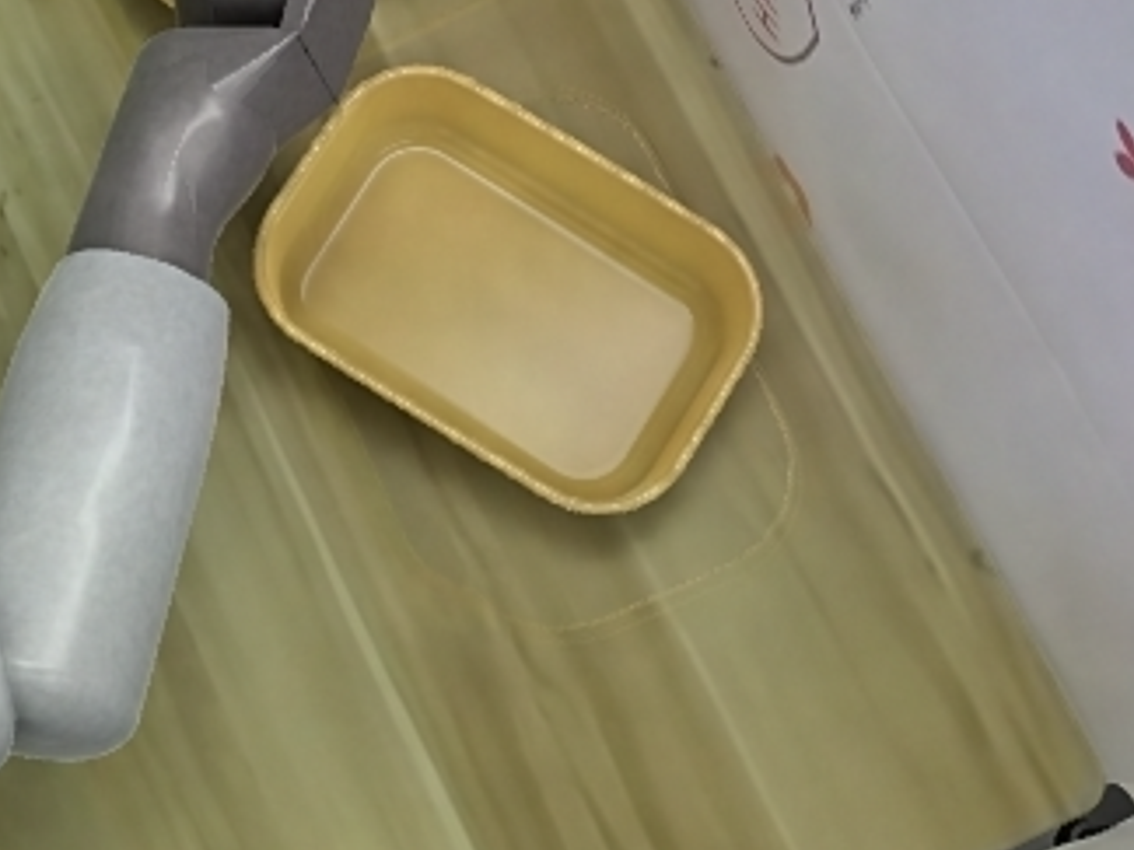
Query: How much is the width of the yellow bin @ (463, 201) (centimetres)? Tell me briefly.
Result: Best guess: 17 cm.
Query: How far away does the yellow bin @ (463, 201) sit from the point where this was shot (centimetres)? Tell me briefly.
Result: The camera is 134 cm from the yellow bin @ (463, 201).
Query: Give the true size of the yellow bin @ (463, 201) along its longest axis. [centimetres] Tell me briefly.
Result: I'd say 25 cm.
